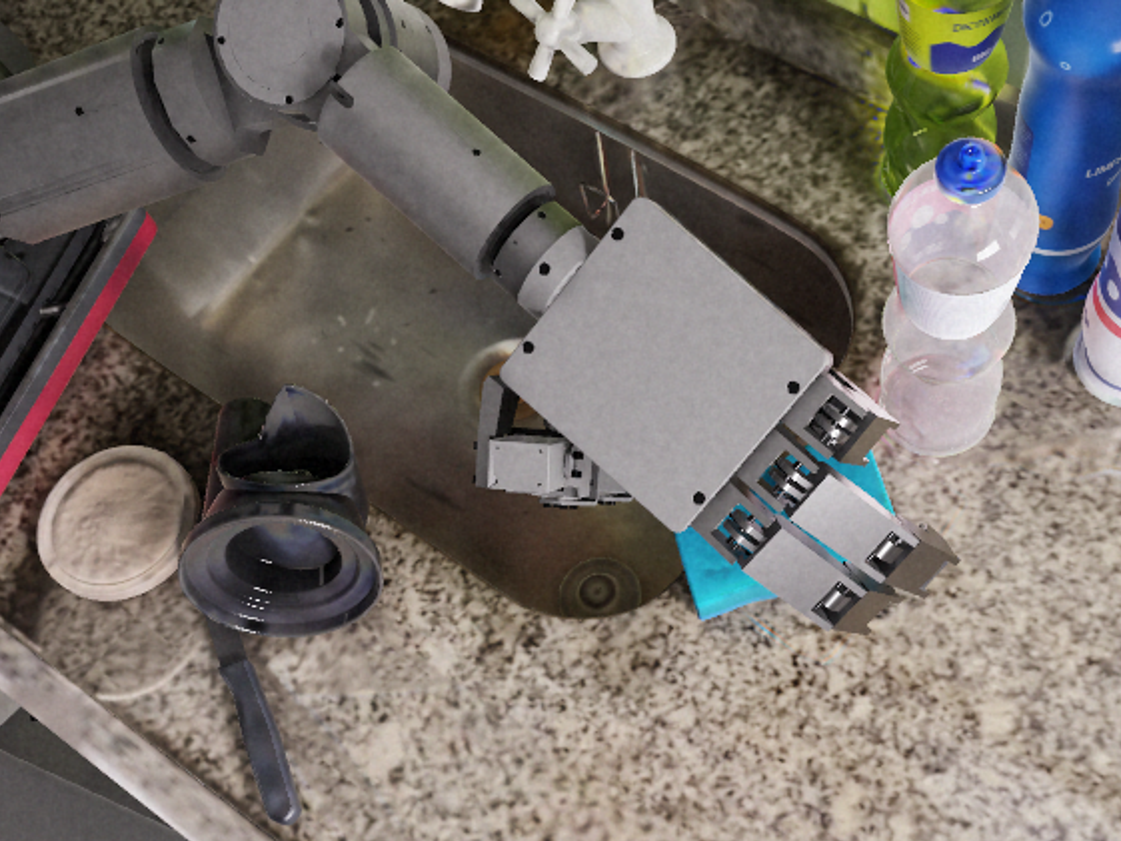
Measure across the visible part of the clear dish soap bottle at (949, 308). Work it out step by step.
Actual span ≈ 6.2 cm
Endpoints: (885, 303), (1014, 314)
Apparent span = √((1014 - 885)² + (314 - 303)²) = 129 px
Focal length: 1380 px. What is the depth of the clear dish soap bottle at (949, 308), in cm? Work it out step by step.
Depth = focal length · actual span / apparent span = 1380 · 6.2 / 129 = 66.3 cm
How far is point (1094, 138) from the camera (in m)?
0.65
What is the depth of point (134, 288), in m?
0.93
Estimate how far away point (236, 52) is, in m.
0.58
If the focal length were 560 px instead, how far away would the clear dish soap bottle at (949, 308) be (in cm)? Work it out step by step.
Depth = focal length · actual span / apparent span = 560 · 6.2 / 129 = 26.9 cm
